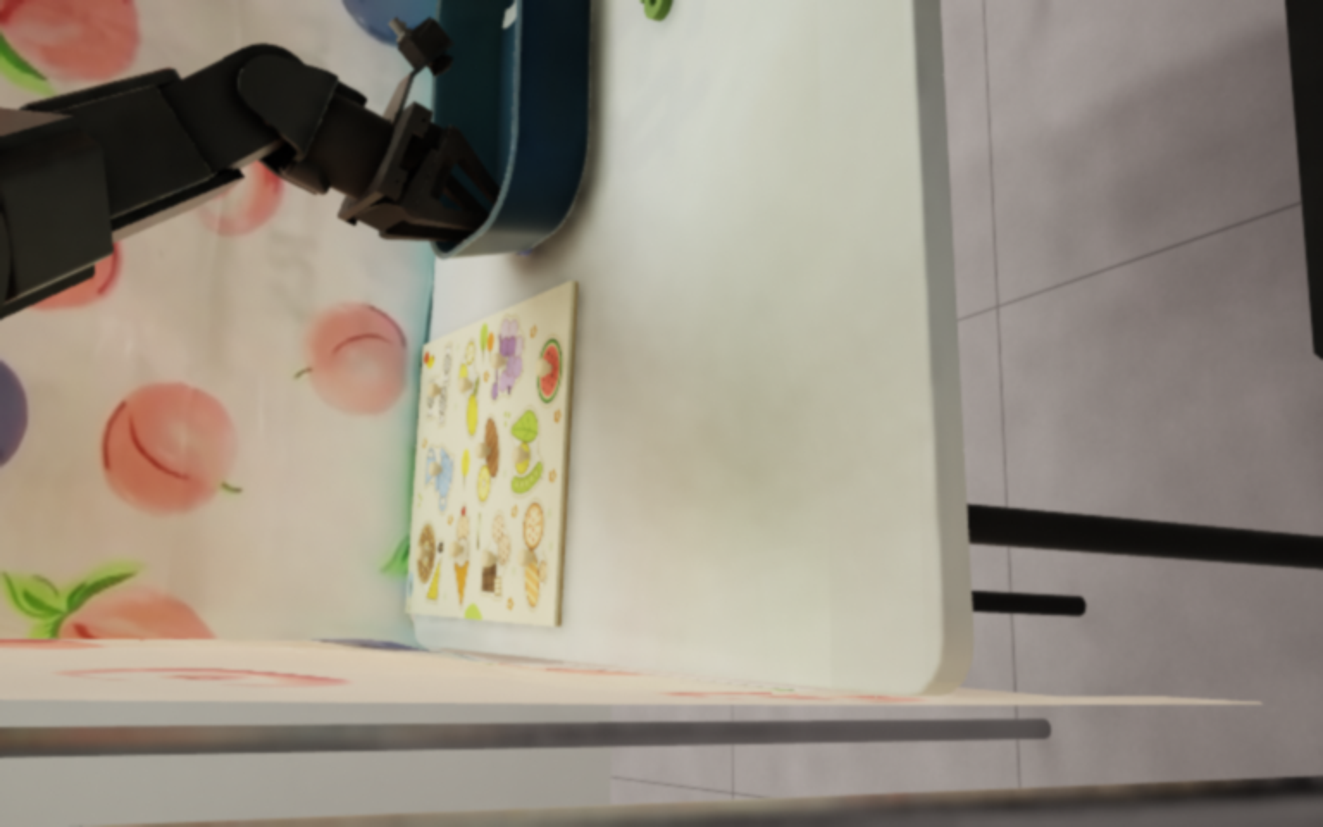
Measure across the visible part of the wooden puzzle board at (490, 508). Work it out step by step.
Actual size ≈ 22.0 cm
Endpoints: (483, 619), (503, 310)
Size in pixels = √((503 − 483)² + (619 − 310)²) = 310 px
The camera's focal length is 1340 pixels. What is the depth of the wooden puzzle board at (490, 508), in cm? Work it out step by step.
Distance from the camera = focal length × actual size / size in pixels = 1340 × 22.0 / 310 = 95.1 cm
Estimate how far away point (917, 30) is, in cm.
58.9
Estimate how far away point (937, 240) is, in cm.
57.1
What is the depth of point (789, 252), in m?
0.656
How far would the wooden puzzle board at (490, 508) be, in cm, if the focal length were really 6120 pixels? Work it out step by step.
Distance from the camera = focal length × actual size / size in pixels = 6120 × 22.0 / 310 = 434.3 cm
